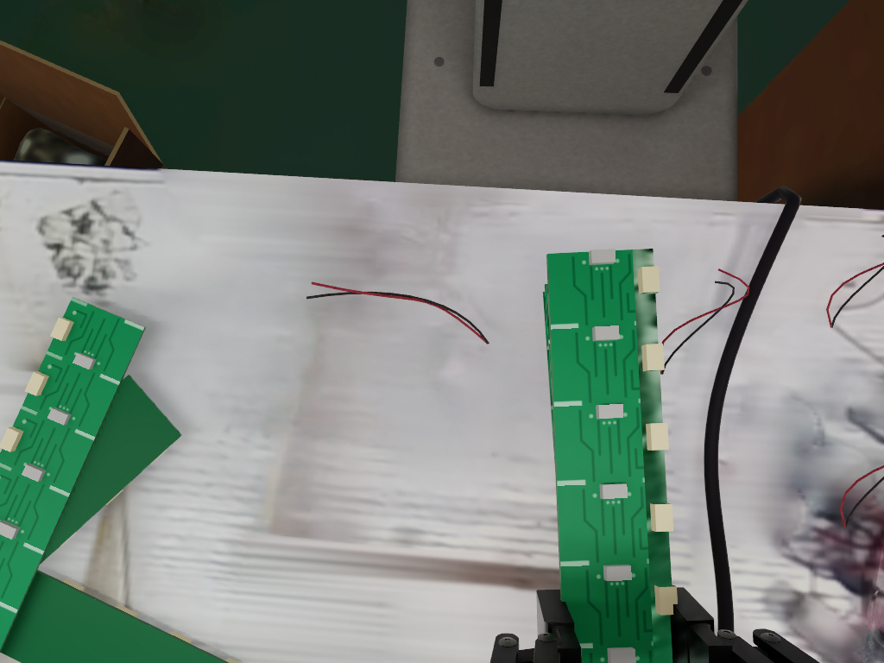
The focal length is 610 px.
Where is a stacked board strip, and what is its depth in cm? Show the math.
Pixel: (605, 471)
Edge pixels: (555, 459), (664, 454)
Span in pixels = √((664 − 555)² + (459 − 454)²) = 109 px
Actual span ≈ 3.1 cm
Depth = focal length × actual span ÷ span in pixels = 610 × 3.1 ÷ 109 = 17.3 cm
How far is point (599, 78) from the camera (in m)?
0.625
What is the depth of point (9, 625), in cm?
21.8
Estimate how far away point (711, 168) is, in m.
0.690
